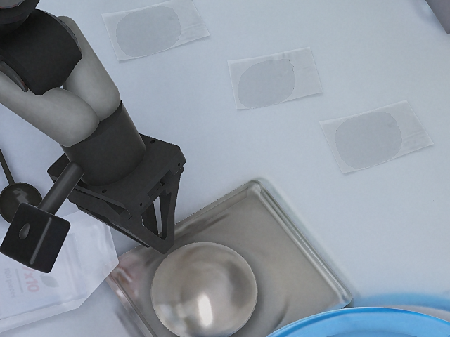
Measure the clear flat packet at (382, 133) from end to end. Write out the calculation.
Real size: about 9.3 cm
Endpoints: (330, 148), (421, 123)
Size in the image = sqrt((421 - 330)^2 + (148 - 123)^2) = 94 px
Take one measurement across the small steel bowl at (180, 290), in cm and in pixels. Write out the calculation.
Real size: about 9.0 cm
Endpoints: (150, 289), (257, 289)
Size in the image = 257 - 150 = 107 px
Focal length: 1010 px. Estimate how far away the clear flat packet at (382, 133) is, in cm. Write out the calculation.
Depth = focal length * real size / size in the image = 1010 * 9.3 / 94 = 99.9 cm
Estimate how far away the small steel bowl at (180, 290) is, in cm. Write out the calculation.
Depth = focal length * real size / size in the image = 1010 * 9.0 / 107 = 85.0 cm
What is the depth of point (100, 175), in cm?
76.2
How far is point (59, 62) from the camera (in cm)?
73.0
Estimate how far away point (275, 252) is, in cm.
89.1
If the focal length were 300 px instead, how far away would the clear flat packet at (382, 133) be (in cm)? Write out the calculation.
Depth = focal length * real size / size in the image = 300 * 9.3 / 94 = 29.7 cm
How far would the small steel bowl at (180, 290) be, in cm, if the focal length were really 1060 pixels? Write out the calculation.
Depth = focal length * real size / size in the image = 1060 * 9.0 / 107 = 89.2 cm
